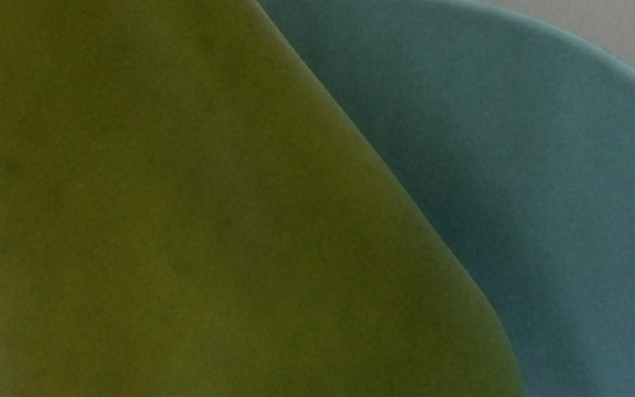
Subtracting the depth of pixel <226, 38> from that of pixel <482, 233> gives 5 cm.
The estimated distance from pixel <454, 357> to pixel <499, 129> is 5 cm.
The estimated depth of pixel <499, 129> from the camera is 15 cm.
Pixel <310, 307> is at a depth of 10 cm.
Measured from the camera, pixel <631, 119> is 13 cm away.
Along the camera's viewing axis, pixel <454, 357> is 11 cm out.
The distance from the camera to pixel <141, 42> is 10 cm.
